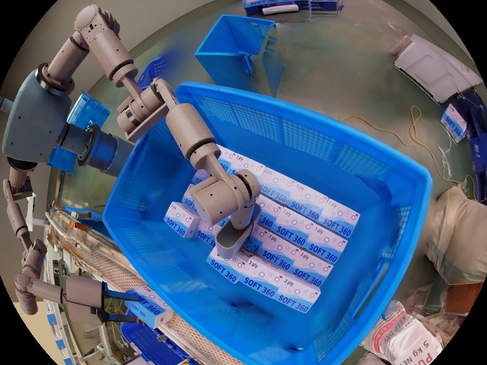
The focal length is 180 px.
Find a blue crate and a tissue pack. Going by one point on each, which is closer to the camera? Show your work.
Blue crate: at (245, 60), depth ≈ 96.8 cm
Tissue pack: at (300, 200), depth ≈ 56.6 cm
Comparison: 56.6 < 96.8
Closer: tissue pack
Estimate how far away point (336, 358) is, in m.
0.199
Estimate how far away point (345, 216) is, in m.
0.509
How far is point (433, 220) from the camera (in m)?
0.758
